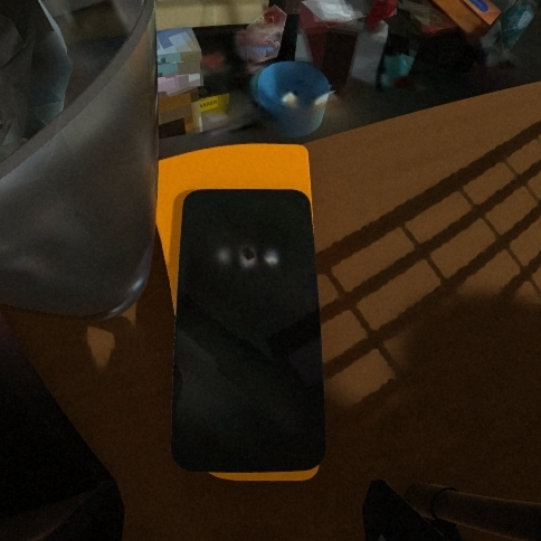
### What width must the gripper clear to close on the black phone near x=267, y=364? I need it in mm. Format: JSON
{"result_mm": 70}

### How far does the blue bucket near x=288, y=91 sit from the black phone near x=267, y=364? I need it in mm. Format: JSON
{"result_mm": 1048}

